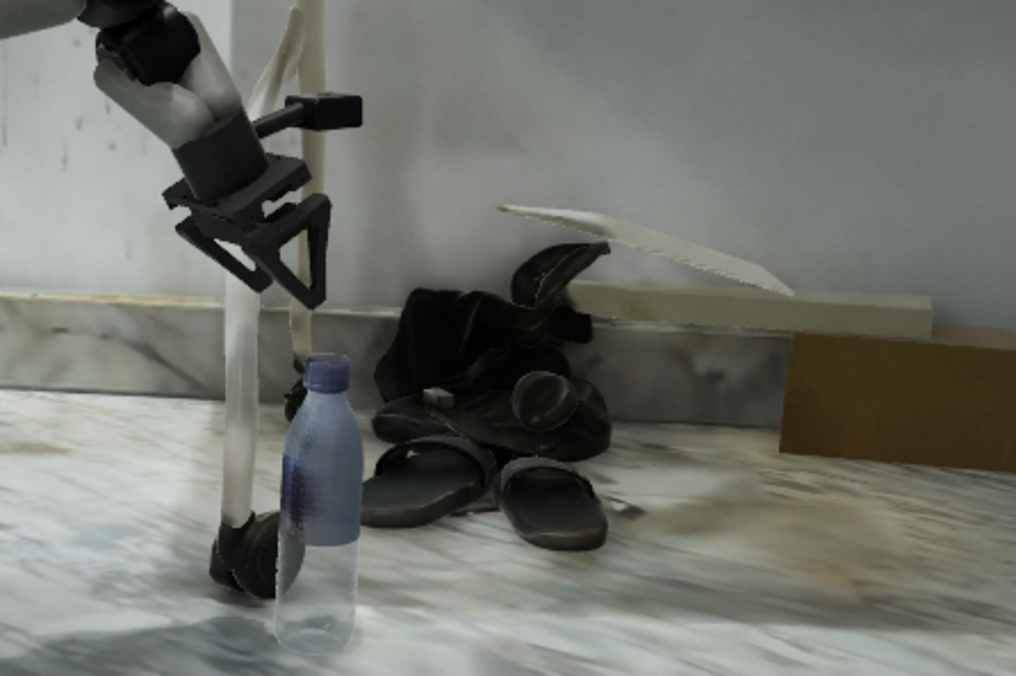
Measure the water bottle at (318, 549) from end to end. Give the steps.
True size ≈ 19.2 cm
Opposite edges: (312, 655), (327, 393)
Apparent size = √((327 − 312)² + (655 − 393)²) = 262 px
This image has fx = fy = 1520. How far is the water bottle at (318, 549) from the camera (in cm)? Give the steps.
Distance = focal length × true size / apparent size = 1520 × 19.2 / 262 = 111.4 cm
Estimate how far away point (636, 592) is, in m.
1.28
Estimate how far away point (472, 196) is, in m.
1.86
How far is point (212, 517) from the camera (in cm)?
141.5
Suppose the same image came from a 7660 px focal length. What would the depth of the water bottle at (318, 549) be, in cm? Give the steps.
Distance = focal length × true size / apparent size = 7660 × 19.2 / 262 = 561.3 cm
